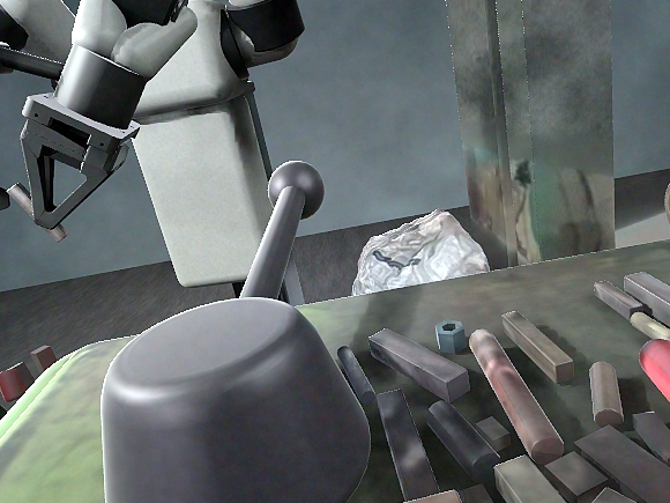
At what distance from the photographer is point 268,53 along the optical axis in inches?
29.84

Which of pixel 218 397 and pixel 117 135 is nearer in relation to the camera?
pixel 218 397

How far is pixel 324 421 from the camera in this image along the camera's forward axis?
14.7 cm

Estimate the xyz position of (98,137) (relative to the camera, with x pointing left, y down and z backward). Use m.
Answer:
(0.170, -0.082, -0.401)

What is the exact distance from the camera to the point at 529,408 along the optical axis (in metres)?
0.158

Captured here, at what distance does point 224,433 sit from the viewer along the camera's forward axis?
0.133m

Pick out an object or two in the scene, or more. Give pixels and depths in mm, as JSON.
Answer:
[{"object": "dark grey metal bar", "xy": [410, 459], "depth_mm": 152}, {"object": "metal dowel", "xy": [352, 371], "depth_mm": 203}, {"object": "headstock lever", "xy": [302, 434], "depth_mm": 141}]

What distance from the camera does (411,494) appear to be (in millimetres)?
140

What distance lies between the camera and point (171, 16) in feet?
1.436

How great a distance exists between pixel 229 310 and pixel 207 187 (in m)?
0.677

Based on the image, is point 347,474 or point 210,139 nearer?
point 347,474

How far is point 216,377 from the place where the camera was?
0.136 metres

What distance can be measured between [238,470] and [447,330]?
109 millimetres

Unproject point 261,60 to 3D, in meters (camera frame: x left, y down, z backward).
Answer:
(0.102, -0.267, -0.767)

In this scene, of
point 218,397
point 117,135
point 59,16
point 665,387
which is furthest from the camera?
point 59,16

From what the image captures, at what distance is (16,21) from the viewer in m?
0.709

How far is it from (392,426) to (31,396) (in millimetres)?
196

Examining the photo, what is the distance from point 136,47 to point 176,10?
0.048 meters
